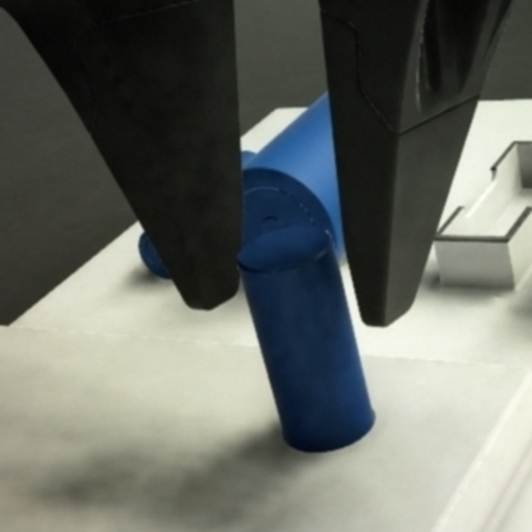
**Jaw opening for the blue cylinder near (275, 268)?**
1.6 cm

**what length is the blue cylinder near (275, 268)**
3.9 cm

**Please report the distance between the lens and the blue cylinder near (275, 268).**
19.4 cm

